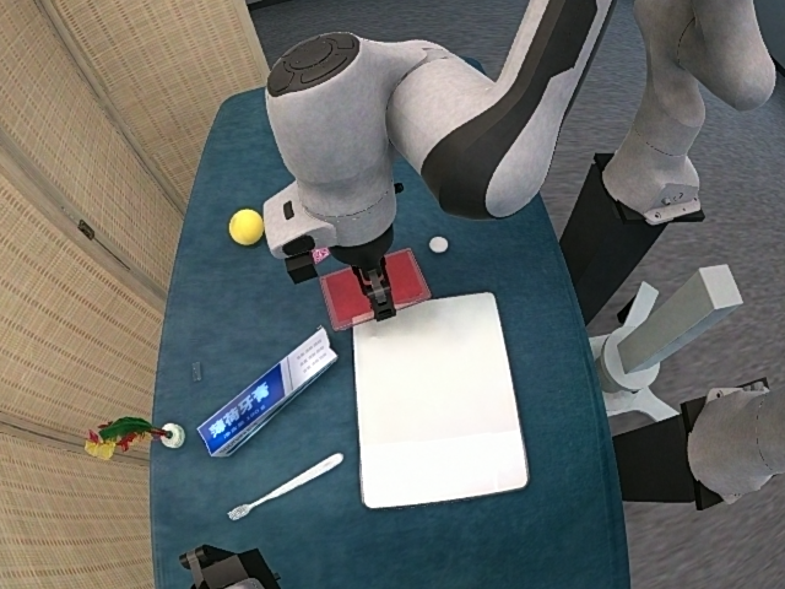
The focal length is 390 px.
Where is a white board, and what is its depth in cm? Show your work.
Pixel: (420, 435)
Opposite edges: (355, 412), (516, 389)
Span in pixels = sqrt((516 - 355)**2 + (412 - 389)**2) = 163 px
Physical span ~ 22.3 cm
Distance = focal length * physical span / span in pixels = 390 * 22.3 / 163 = 53.4 cm
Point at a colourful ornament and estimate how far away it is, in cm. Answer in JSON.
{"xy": [108, 431], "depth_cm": 37.7}
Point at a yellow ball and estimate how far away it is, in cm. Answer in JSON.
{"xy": [243, 222], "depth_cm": 62.7}
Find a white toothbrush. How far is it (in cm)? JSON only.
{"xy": [239, 511], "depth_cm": 46.5}
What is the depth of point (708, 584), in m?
0.782
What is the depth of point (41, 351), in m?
0.623
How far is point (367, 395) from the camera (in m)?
0.532
